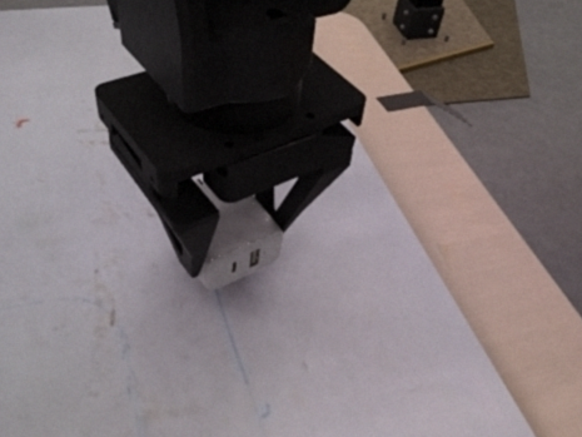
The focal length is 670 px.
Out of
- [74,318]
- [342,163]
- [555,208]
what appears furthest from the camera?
[555,208]

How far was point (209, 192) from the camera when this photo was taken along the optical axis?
360mm

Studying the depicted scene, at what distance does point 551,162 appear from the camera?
1669 millimetres

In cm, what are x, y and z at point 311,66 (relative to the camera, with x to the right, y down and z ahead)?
(0.9, -7.0, 31.1)

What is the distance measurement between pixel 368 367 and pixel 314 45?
0.335 metres

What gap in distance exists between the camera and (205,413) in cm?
31.5

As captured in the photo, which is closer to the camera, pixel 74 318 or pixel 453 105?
pixel 74 318

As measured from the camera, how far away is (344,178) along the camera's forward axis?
0.444 metres

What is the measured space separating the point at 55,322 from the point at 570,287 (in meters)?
1.255

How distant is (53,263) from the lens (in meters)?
0.368

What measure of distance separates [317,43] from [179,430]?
386 millimetres

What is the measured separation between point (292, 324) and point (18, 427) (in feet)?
0.460

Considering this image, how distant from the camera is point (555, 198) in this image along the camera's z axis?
1.573m

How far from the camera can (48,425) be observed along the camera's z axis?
0.303 metres

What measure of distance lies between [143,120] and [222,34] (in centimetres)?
5.9

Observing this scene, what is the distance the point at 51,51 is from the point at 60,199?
0.159m

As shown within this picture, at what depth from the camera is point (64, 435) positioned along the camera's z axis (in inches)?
11.84

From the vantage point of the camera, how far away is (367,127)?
0.515 m

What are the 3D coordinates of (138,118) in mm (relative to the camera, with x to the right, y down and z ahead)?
(-62, -40, 273)

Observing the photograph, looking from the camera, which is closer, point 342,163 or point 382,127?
point 342,163

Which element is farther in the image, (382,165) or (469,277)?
(382,165)

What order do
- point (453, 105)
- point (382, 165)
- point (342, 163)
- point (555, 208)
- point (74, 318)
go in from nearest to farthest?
point (342, 163)
point (74, 318)
point (382, 165)
point (555, 208)
point (453, 105)

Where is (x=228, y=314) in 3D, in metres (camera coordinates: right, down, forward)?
(-0.033, 0.051, 0.357)
